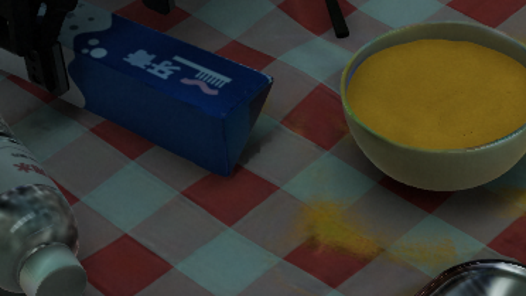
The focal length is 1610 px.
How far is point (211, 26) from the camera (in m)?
1.02
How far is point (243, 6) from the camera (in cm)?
103.3
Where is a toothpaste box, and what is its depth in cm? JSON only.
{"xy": [152, 64], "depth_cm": 91.8}
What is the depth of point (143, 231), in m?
0.88
